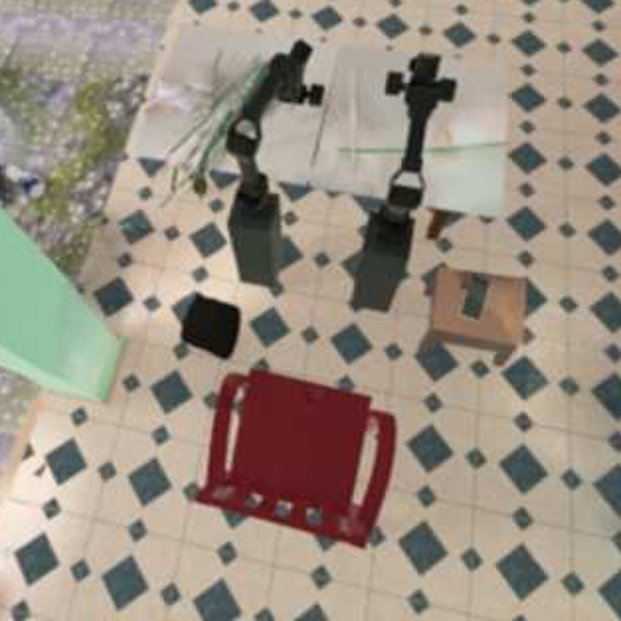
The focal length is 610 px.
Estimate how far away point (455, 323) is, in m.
2.000
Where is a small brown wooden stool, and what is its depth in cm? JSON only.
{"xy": [509, 313], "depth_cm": 200.4}
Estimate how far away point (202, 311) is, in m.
2.255
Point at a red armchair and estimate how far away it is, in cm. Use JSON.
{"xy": [273, 438], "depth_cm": 186.6}
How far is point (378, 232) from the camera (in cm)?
186.3
